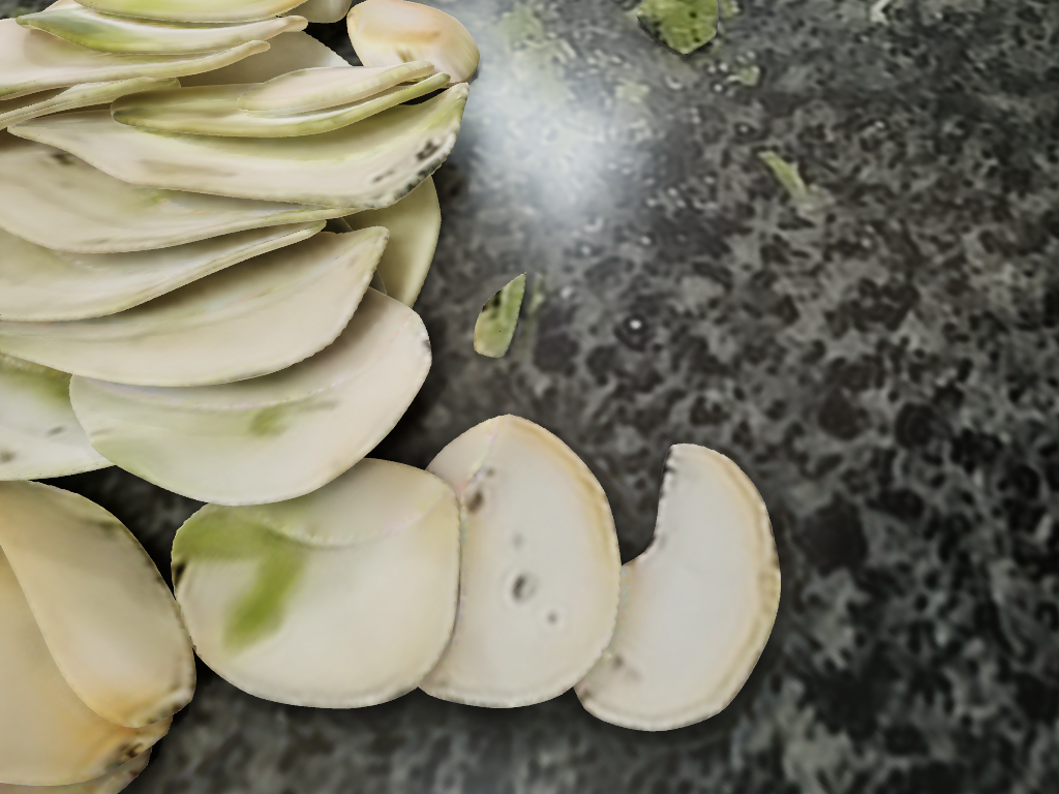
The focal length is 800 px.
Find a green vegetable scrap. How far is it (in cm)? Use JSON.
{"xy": [494, 340], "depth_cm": 16.3}
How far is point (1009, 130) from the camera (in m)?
0.189
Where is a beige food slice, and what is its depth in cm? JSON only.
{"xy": [131, 619], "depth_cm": 13.4}
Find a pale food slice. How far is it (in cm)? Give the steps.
Pixel: (319, 623)
Edges: (188, 635), (459, 554)
Span in pixels = √((459 − 188)² + (635 − 554)²) = 283 px
Physical span ≈ 4.8 cm
Depth = focal length × physical span / span in pixels = 800 × 4.8 / 283 = 13.6 cm
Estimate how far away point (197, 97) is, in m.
0.162
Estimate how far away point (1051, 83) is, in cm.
19.5
